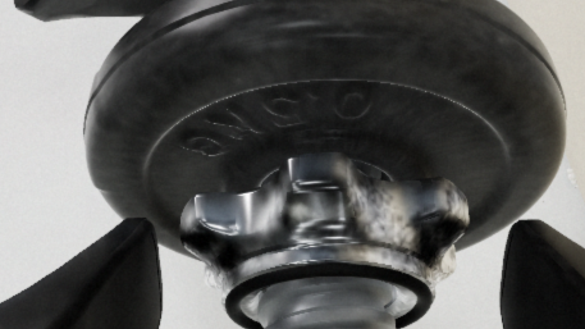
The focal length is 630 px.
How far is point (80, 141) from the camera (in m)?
0.51
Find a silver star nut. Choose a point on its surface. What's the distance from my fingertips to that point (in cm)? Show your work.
Where the fingertips would meet: pixel (330, 263), depth ~ 12.5 cm
Silver star nut: pixel (257, 248), depth ~ 10.2 cm
Forward = object depth - fingertip depth = 10.2 - 12.5 = -2.3 cm
Right of the fingertips ~ -1.3 cm
Down from the fingertips ~ -0.5 cm
Total distance = sqrt(forward**2 + right**2 + down**2) = sqrt((-2.3)**2 + (-1.3)**2 + (-0.5)**2) = 2.7 cm
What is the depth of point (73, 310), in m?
0.09
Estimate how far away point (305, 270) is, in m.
0.10
